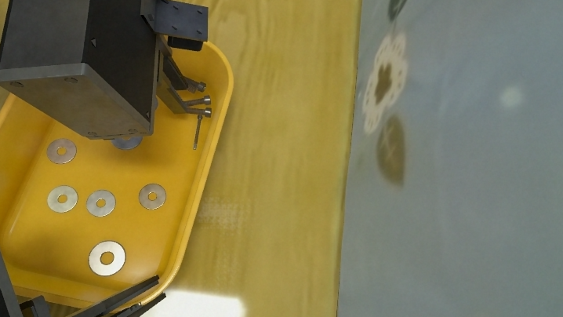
Prompt: Report the depth value at the spot at column 84, row 101. I need it in millimetres. Tell me briefly.
Response: Depth: 191 mm.

Prompt: Can you tell how far the spot at column 72, row 61 is from the camera (millimetres)? Tell me briefly.
Response: Depth: 169 mm.

Prompt: Of the two, the spot at column 116, row 304 and the spot at column 30, row 150, which one is farther back? Tell me briefly.
Response: My answer is the spot at column 30, row 150.

Prompt: i need the depth for the spot at column 112, row 159
I need it in millimetres. Tell me briefly.
Response: Its depth is about 358 mm.

Prompt: how much behind the spot at column 172, row 278 is the spot at column 42, row 149
I need it in millimetres. Tell me briefly.
Response: Just about 61 mm.

Prompt: Kindly provide the distance between the spot at column 112, row 159 and the spot at column 172, row 278. I need it in millimetres. Tell me briefly.
Response: approx 139 mm

Prompt: what's the real distance the spot at column 116, row 304 to the spot at column 42, row 149
I need it in millimetres. Tell me briefly.
Response: My estimate is 174 mm.

